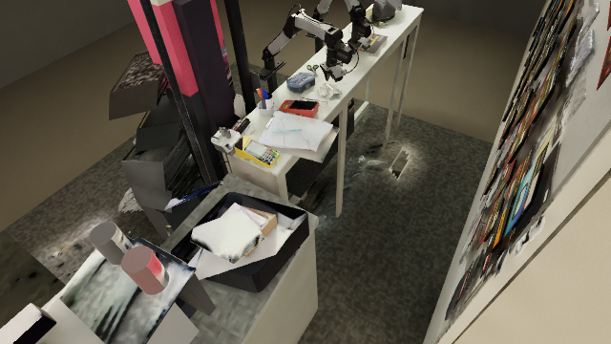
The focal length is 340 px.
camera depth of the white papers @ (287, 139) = 1.6m
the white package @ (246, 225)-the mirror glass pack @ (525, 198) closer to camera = the mirror glass pack
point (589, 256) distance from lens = 0.8m
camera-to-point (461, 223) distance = 2.7m
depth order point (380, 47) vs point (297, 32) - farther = point (380, 47)
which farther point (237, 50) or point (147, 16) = point (237, 50)
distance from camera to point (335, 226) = 2.7m
